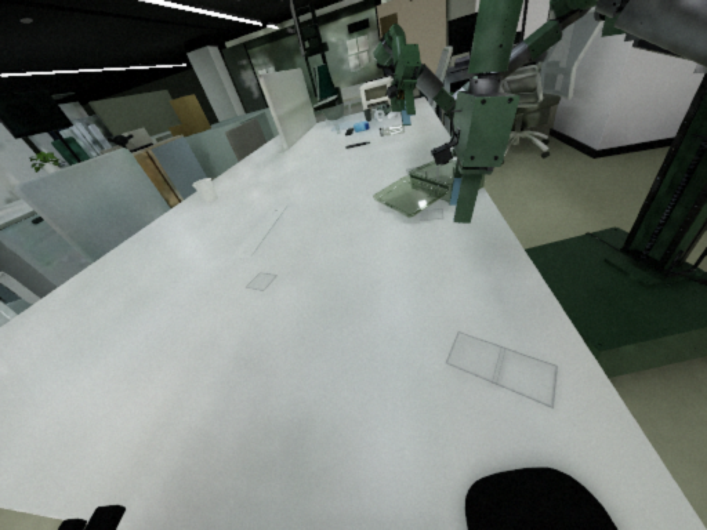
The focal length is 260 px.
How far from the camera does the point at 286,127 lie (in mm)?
1604

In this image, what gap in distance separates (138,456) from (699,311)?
139.1 cm

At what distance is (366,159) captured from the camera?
106.9 centimetres

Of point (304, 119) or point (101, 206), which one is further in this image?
point (304, 119)

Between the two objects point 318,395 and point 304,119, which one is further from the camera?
point 304,119

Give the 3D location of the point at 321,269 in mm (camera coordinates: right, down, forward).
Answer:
(-67, 10, 535)

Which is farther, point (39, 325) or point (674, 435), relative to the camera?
point (674, 435)

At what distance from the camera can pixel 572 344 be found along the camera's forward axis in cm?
30.5

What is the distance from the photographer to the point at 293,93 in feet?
5.807

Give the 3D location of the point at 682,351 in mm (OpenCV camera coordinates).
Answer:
(1030, 270, 816)

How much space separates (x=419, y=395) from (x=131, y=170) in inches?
58.36

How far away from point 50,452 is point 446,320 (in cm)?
56.5

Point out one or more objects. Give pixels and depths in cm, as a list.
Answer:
- clear plastic panel (510, 369): 29.5 cm
- clear grey-green hinged box (408, 188): 68.3 cm

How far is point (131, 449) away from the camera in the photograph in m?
0.326

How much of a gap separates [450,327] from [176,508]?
367 millimetres

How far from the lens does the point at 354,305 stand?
0.434 meters

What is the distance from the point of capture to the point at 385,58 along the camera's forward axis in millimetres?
828

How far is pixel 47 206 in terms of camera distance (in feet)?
2.890
